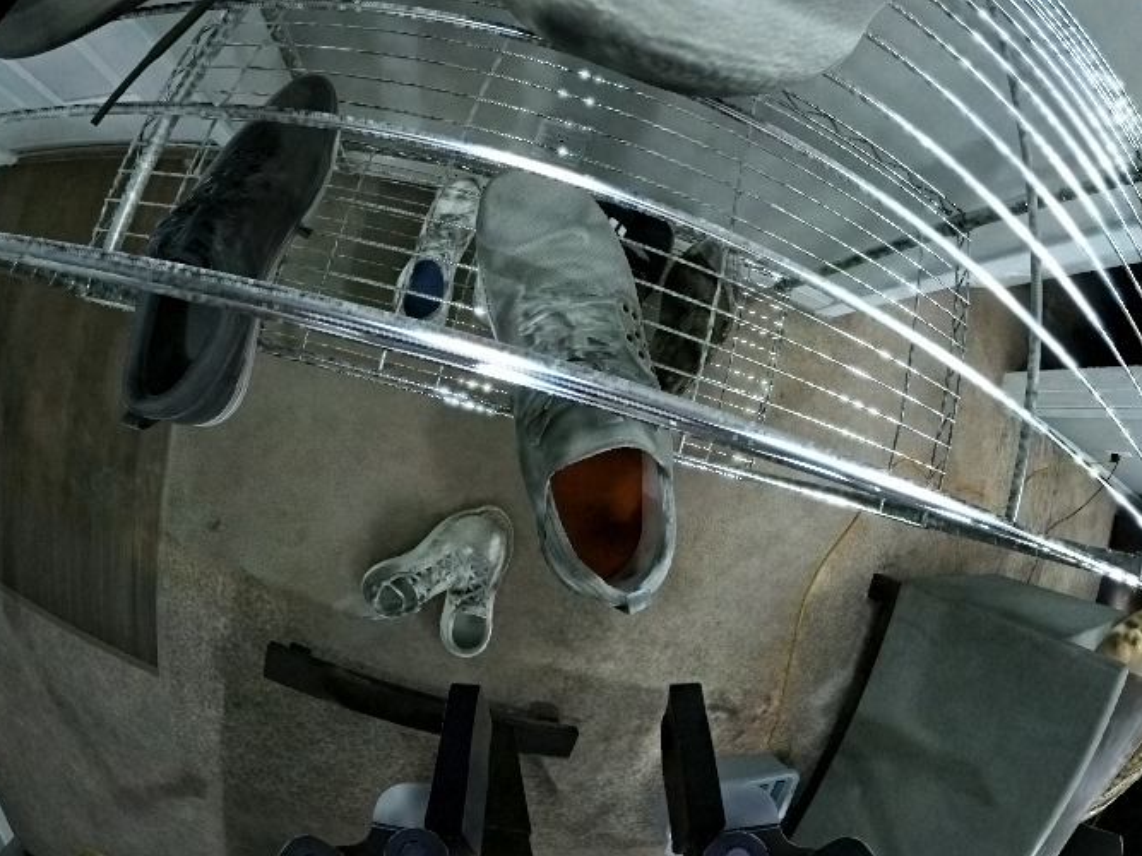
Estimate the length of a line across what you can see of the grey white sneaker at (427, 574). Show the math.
Actual size ≈ 9.0 cm
Endpoints: (412, 550), (439, 592)
Apparent size = √((439 - 412)² + (592 - 550)²) = 50 px
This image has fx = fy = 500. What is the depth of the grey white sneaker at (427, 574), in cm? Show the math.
Distance = focal length · actual size / apparent size = 500 · 9.0 / 50 = 90.0 cm
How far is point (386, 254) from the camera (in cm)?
86.5
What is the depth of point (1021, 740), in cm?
52.5
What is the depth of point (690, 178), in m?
0.698
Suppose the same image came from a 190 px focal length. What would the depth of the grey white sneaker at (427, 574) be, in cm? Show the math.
Distance = focal length · actual size / apparent size = 190 · 9.0 / 50 = 34.2 cm
